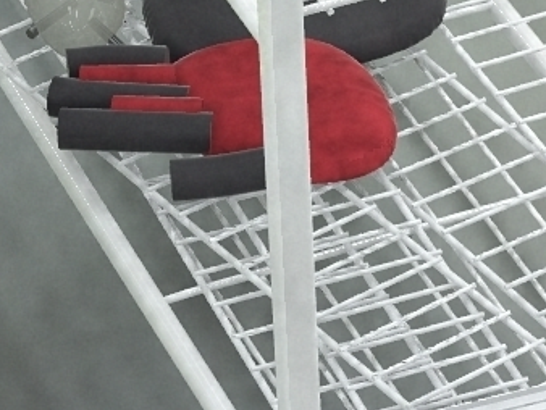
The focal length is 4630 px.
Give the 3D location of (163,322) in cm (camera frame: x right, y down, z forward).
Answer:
(-5.2, 5.6, 220.1)

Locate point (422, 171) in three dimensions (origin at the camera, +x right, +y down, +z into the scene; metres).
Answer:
(0.080, -0.018, 2.473)

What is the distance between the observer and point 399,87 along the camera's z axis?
2.536m

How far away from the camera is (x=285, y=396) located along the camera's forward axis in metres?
2.022

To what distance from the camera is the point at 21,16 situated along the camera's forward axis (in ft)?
8.558

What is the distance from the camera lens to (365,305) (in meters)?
2.190

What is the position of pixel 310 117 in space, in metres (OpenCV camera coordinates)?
(0.019, -0.043, 2.266)

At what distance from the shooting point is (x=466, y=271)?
2.402m

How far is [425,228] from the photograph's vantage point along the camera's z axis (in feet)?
7.399

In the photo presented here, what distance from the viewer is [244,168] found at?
2.239 m

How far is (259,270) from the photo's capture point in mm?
2231

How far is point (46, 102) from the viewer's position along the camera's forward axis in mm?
2328
